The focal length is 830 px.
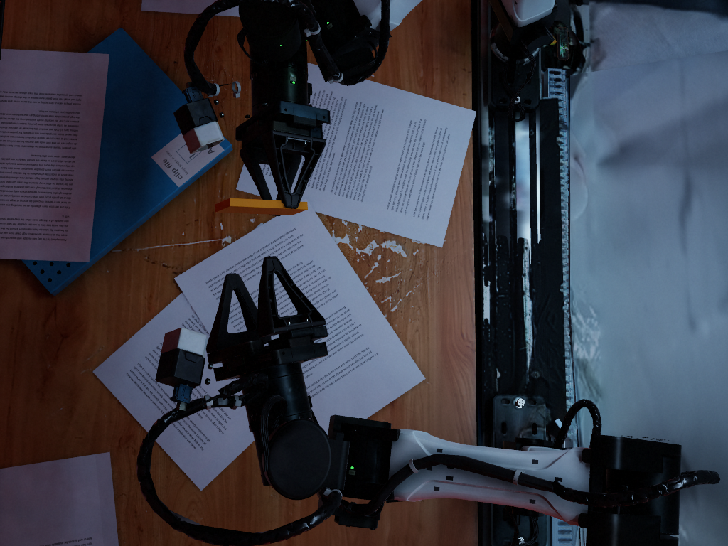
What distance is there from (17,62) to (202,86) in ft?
1.488

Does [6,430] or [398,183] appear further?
[398,183]

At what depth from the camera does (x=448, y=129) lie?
118.8 centimetres

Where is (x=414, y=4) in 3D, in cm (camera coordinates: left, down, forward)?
(-5.3, -28.5, 88.0)

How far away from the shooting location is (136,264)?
1.113 metres

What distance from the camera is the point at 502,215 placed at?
46.36 inches

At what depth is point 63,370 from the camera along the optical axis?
3.537ft

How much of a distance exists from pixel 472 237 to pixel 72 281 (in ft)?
1.792

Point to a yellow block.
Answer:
(262, 204)

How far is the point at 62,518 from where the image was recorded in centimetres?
104.1

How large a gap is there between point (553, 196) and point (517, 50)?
0.212 metres

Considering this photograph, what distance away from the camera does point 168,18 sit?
118.4 centimetres

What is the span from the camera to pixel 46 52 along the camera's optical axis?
45.03 inches

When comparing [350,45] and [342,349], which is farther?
[342,349]

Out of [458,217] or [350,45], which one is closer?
[350,45]

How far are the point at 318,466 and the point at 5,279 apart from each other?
61.7 cm

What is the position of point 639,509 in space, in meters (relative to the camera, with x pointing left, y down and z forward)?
(-0.234, 0.201, 0.705)

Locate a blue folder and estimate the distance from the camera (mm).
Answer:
[138, 180], 1113 mm

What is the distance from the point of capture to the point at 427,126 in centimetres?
118.6
